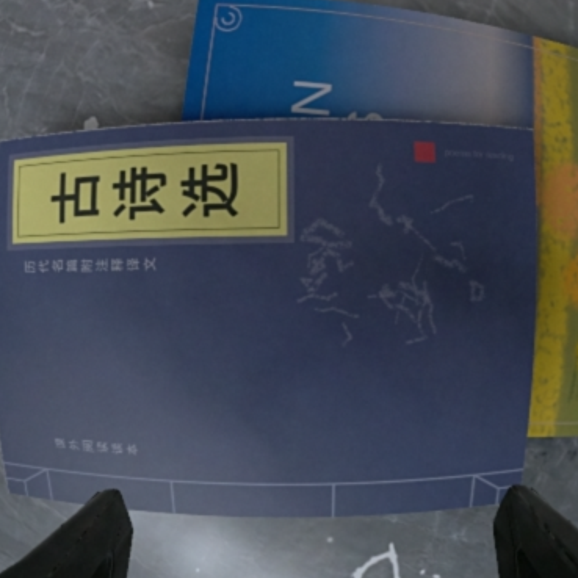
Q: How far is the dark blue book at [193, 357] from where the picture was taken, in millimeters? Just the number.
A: 142
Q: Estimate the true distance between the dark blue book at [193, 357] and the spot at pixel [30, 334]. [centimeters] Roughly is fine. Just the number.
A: 6
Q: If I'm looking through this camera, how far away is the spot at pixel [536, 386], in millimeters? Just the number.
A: 155
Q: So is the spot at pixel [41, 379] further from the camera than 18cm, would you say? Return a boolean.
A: false
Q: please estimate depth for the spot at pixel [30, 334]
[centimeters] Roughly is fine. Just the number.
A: 14
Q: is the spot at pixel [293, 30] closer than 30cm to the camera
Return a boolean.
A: true
